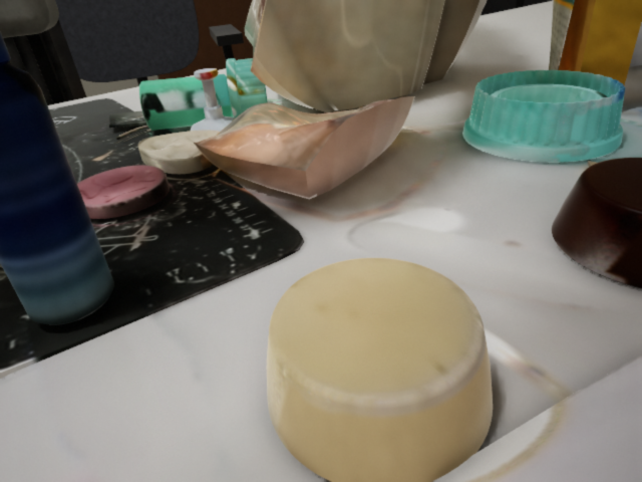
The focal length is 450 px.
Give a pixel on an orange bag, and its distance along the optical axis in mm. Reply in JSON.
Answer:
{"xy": [293, 168], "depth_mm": 218}

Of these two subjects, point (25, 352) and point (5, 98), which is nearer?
point (5, 98)

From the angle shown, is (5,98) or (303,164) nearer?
(5,98)

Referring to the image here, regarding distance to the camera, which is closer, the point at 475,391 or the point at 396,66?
the point at 475,391

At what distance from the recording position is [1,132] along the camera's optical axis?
12.8 centimetres

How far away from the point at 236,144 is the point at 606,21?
9.81 inches

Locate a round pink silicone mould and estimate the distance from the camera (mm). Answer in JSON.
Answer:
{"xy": [129, 189], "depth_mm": 251}

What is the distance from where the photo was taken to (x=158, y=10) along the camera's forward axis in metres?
1.434

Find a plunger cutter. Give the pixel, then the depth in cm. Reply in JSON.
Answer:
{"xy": [217, 116], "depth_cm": 32.7}

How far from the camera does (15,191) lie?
0.447 ft

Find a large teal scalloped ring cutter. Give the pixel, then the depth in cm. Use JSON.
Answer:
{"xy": [597, 126], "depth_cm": 24.6}

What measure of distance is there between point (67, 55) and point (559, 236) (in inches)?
30.13

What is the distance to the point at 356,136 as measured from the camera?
235mm

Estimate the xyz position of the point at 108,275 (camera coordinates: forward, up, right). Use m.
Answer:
(0.174, -0.014, -0.083)

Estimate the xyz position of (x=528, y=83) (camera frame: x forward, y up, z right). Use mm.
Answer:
(309, 109, 144)

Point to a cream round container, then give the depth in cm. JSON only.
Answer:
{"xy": [350, 409], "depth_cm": 9.8}

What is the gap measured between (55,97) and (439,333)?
718mm

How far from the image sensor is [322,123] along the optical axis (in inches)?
9.16

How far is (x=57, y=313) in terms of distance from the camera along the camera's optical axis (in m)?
0.160

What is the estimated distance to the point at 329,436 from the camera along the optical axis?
0.337ft

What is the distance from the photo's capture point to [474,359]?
0.341ft

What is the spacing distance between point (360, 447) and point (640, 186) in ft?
0.479
